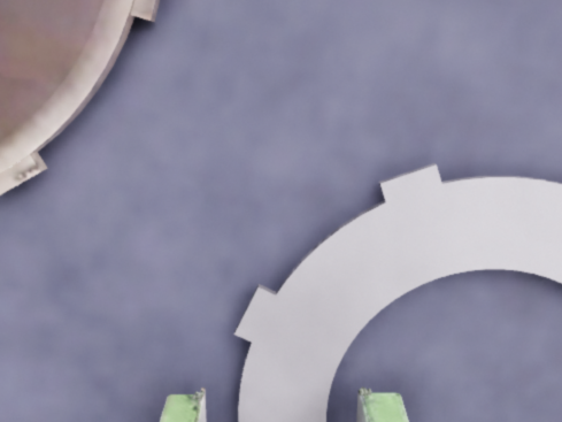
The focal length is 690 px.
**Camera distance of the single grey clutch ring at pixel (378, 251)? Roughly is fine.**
5 inches

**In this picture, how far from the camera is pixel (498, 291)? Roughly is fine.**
5 inches

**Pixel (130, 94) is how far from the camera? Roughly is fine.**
5 inches

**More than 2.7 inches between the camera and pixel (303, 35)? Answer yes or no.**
yes

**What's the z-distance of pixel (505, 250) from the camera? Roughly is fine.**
5 inches

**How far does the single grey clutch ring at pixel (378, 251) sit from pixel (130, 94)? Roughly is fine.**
2 inches

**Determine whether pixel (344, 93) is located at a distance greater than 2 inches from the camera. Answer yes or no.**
yes

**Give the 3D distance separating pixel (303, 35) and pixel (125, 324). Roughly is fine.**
3 inches

